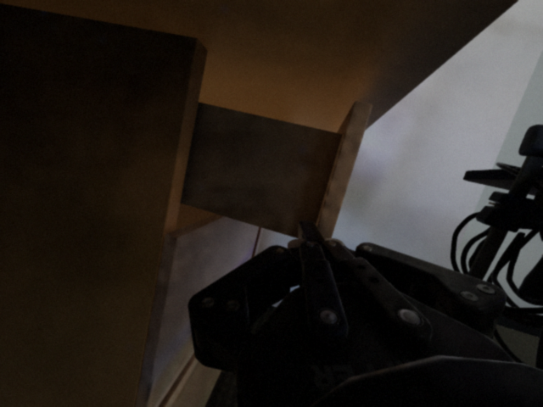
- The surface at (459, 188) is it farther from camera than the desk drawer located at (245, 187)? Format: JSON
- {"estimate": true}
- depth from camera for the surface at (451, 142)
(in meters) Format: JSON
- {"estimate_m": 0.825}
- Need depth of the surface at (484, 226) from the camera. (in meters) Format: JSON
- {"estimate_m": 1.402}
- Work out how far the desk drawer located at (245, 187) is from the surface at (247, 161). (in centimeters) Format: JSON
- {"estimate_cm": 2.4}
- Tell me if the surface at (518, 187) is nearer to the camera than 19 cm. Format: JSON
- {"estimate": false}
